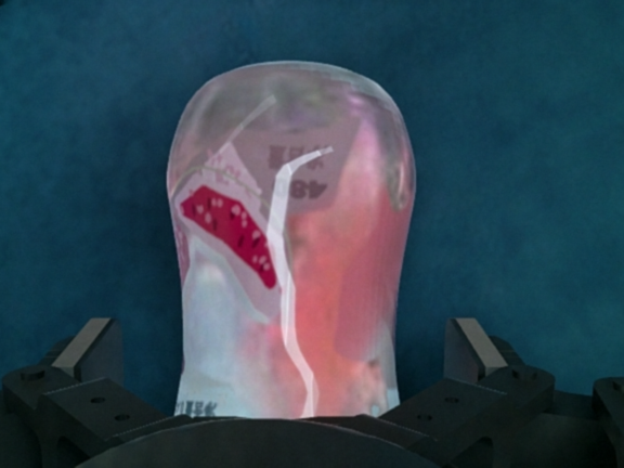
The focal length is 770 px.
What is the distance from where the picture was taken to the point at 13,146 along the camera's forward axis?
27.2cm

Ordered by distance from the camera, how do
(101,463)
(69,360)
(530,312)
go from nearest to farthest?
(101,463)
(69,360)
(530,312)

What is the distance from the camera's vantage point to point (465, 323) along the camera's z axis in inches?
7.62

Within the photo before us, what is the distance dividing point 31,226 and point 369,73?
12.7 cm

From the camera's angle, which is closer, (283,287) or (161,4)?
(283,287)

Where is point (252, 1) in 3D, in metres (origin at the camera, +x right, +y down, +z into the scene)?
(-0.020, -0.081, 0.266)

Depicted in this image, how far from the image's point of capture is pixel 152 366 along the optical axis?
0.249 m

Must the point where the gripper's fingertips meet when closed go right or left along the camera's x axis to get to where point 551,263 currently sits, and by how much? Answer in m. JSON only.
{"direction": "right", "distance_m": 0.080}

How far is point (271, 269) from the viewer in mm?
185

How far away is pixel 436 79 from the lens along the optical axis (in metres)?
0.250

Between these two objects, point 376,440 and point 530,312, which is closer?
point 376,440

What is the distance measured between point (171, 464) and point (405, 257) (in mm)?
175

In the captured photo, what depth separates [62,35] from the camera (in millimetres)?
277

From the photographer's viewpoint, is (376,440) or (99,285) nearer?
(376,440)

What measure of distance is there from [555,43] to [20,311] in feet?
0.648

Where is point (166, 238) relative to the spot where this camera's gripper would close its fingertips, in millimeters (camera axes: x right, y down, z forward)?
(-41, -29, 47)

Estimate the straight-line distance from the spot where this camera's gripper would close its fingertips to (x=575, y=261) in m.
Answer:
0.093

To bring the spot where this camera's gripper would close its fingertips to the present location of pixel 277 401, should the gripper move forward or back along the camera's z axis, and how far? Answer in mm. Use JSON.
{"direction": "back", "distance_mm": 29}

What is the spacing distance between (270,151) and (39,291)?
0.389 feet

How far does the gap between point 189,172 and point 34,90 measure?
0.362ft

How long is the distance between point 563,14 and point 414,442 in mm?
179

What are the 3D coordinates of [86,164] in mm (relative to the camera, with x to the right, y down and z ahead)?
(-79, -24, 266)

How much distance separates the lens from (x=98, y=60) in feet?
0.893

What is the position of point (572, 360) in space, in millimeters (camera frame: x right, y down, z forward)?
(77, 37, 228)

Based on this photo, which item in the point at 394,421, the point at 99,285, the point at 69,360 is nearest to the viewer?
the point at 394,421

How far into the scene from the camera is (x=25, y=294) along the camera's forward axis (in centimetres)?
26.1

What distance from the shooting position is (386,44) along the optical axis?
0.836 ft
